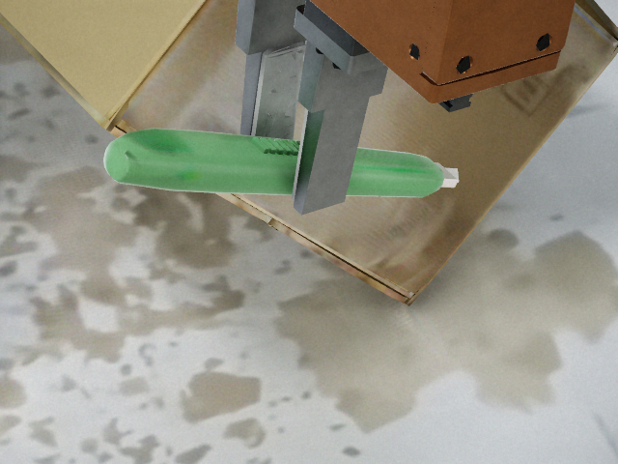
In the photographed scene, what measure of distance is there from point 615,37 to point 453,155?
9.9 cm

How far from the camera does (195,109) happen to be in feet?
2.80

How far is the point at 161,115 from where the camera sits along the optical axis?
2.774 ft

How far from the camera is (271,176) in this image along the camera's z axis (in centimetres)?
64.3

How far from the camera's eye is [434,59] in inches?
21.76

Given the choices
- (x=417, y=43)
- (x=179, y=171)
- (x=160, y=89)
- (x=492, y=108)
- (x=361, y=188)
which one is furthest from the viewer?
(x=492, y=108)

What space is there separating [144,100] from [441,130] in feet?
0.54

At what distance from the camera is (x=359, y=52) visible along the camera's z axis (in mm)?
589

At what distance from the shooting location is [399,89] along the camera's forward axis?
3.003 ft

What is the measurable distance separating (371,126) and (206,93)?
0.09 m

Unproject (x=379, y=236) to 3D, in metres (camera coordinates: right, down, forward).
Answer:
(0.031, 0.002, 0.969)

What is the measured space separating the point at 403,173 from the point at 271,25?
0.238 feet

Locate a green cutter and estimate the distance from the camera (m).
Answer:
(243, 170), 0.635 m

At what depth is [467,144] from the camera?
966 millimetres

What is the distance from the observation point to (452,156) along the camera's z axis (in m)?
0.96

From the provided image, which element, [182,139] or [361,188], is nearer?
[182,139]

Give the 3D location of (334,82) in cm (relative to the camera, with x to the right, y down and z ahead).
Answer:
(0.7, -4.2, 62.0)

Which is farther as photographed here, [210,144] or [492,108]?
[492,108]
